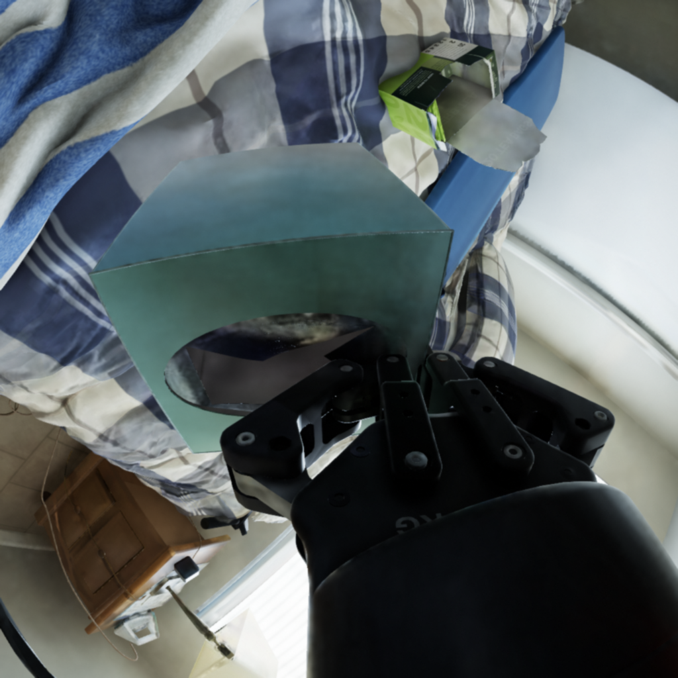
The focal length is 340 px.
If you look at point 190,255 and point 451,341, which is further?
point 451,341

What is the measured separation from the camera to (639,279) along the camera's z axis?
102.4cm

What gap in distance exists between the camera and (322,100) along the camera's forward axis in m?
0.284

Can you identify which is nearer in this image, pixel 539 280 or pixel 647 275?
pixel 647 275

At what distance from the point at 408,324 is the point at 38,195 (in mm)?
218

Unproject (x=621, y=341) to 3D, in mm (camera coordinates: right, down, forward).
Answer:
(1332, 14, 1232)

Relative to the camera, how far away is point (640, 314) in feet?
3.621

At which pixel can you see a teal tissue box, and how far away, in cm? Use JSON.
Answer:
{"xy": [224, 238], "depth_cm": 9.2}

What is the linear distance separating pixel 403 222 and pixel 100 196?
219 mm

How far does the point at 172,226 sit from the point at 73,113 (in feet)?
0.459

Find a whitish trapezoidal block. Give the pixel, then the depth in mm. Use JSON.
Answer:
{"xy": [122, 631], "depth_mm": 796}

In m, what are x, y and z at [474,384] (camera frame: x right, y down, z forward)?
(0.043, 0.014, 0.103)

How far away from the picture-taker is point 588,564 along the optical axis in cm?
2.8

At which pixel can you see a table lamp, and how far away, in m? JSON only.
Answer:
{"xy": [249, 647], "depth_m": 0.770}

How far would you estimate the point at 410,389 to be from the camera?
0.333 ft

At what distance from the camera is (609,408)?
145.0cm

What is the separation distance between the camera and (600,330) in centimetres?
130.2

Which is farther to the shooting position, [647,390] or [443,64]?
[647,390]

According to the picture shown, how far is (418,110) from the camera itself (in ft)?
0.977

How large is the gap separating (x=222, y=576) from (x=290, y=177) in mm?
1626
